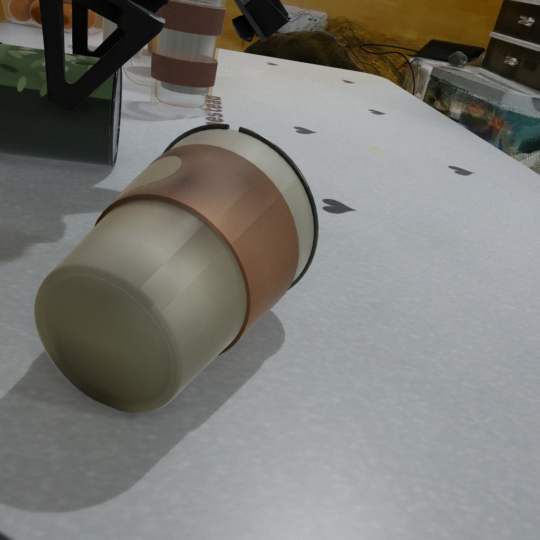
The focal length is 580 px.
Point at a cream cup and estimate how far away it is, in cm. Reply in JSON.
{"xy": [197, 260], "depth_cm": 18.5}
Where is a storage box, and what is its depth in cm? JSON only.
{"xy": [492, 90], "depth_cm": 130.3}
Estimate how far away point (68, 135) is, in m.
0.370
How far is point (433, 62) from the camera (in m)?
1.567
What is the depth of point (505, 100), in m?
1.277
